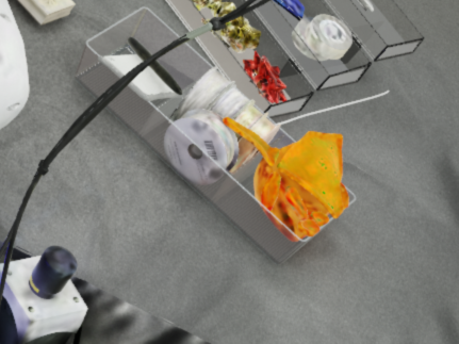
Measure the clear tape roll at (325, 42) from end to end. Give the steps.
Real span ≈ 5.5 cm
Opposite edges: (310, 22), (347, 50)
Apparent span = sqrt((347 - 310)^2 + (50 - 22)^2) = 46 px
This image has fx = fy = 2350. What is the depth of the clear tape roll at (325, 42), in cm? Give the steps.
Distance from the camera = focal length * real span / apparent span = 2350 * 5.5 / 46 = 281.0 cm
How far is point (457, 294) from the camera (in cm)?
270.4
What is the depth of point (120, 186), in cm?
257.2
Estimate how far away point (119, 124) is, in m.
2.64
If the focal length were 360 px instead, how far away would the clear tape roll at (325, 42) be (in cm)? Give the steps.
Distance from the camera = focal length * real span / apparent span = 360 * 5.5 / 46 = 43.0 cm
